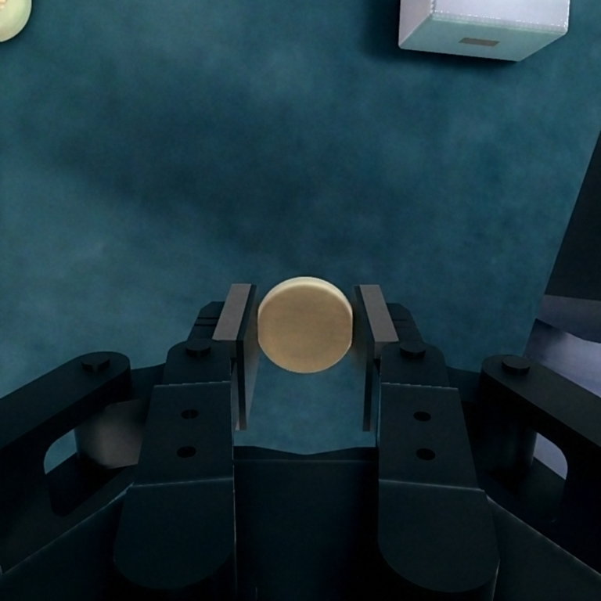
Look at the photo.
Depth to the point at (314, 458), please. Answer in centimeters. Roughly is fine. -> It's 9 cm away.
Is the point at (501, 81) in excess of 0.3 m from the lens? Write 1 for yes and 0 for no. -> 0
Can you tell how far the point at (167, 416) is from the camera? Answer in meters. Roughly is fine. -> Its depth is about 0.08 m.
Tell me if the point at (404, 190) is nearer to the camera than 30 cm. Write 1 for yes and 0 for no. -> 1
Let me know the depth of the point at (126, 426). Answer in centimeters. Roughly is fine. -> That's 11 cm.
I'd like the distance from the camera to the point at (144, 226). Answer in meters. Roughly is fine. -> The camera is 0.19 m from the point at (144, 226).
